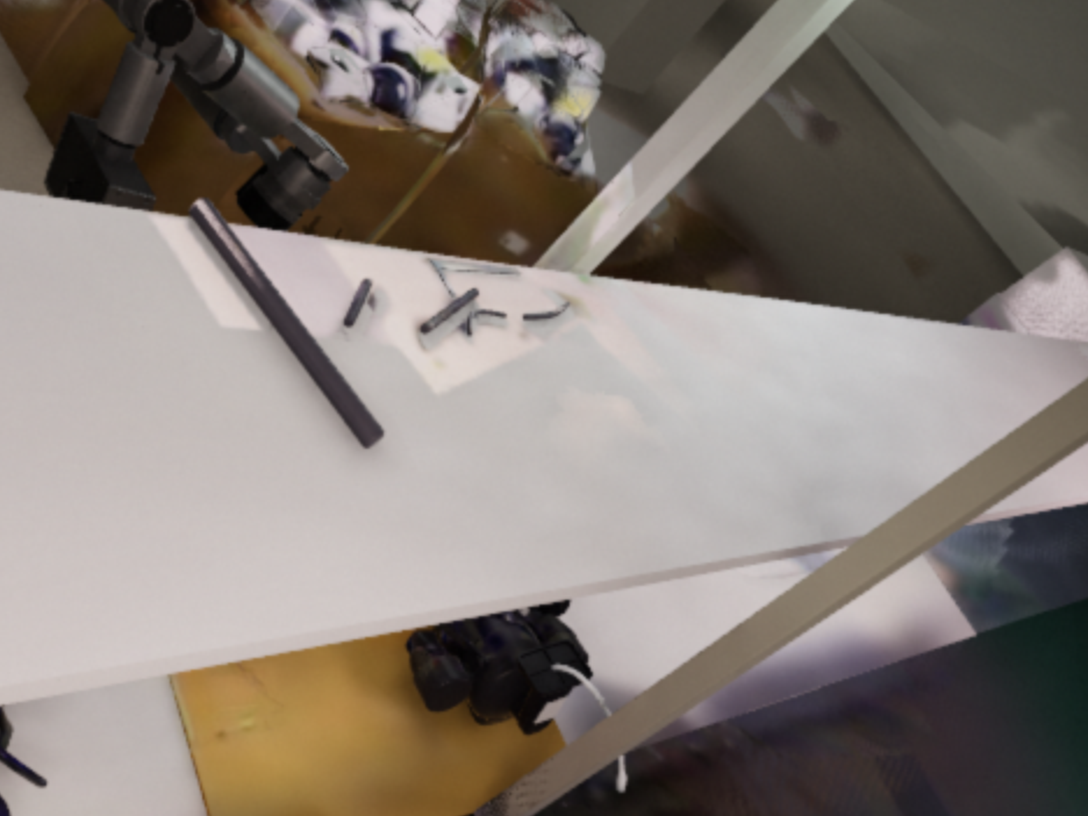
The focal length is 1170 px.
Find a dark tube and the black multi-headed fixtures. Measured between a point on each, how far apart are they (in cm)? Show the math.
Dark tube: at (235, 259), depth ~ 85.5 cm
Black multi-headed fixtures: at (473, 656), depth ~ 131.7 cm
Difference in the image plane ~ 43.6 cm
Depth difference = 131.7 - 85.5 = 46.2 cm
Straight-line distance = sqrt(difference in the image plane**2 + depth difference**2) = sqrt(43.6**2 + 46.2**2) = 63.5 cm
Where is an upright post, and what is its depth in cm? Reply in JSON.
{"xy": [666, 161], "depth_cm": 112.2}
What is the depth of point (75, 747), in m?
1.071
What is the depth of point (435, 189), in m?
2.846
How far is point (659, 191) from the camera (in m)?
1.152
